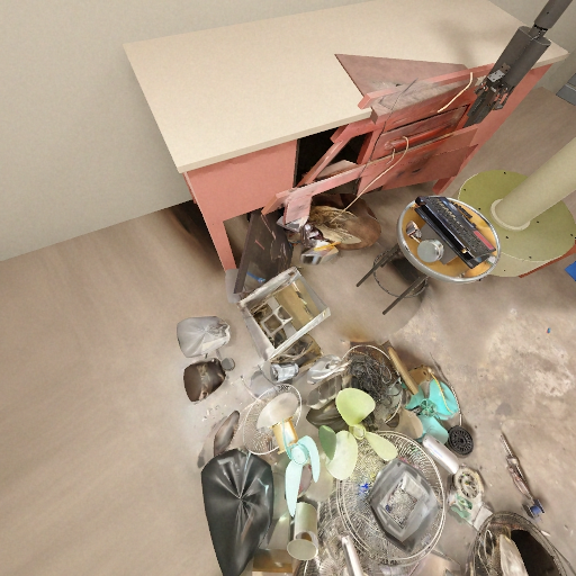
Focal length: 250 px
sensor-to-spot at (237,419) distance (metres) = 1.089
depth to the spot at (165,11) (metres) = 0.874
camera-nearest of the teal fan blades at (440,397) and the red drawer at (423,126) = red drawer
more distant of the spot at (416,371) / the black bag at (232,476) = spot at (416,371)
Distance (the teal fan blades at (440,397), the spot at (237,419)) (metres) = 0.959
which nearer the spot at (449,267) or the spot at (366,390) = spot at (449,267)
